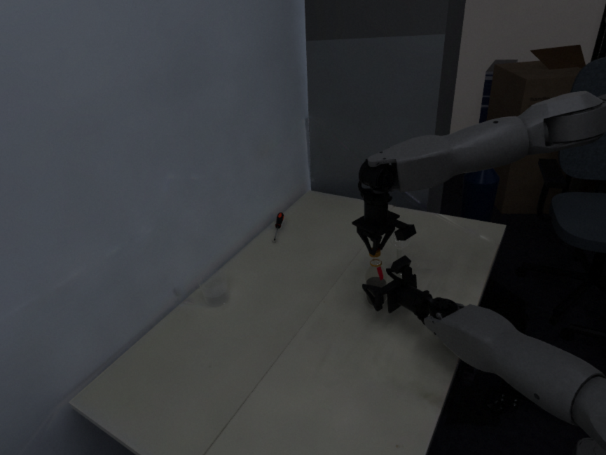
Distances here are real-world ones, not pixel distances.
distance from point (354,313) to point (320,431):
354mm
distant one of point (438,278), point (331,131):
Point (331,131)
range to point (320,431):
832mm
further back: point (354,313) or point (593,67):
Point (593,67)
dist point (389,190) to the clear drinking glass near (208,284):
634mm
